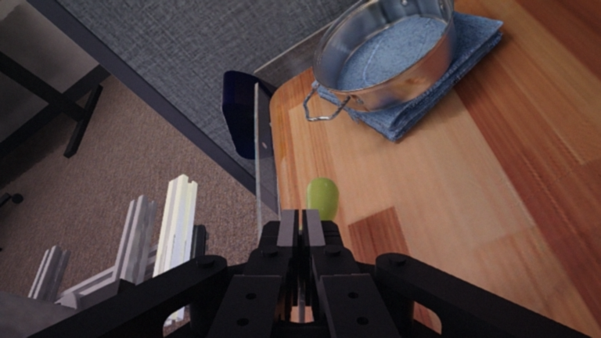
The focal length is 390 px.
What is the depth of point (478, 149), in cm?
21.1
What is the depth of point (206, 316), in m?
0.107
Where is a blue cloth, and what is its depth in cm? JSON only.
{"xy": [468, 47], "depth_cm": 23.8}
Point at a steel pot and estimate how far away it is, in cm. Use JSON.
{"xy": [350, 29], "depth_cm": 29.3}
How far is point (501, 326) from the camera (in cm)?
8.3
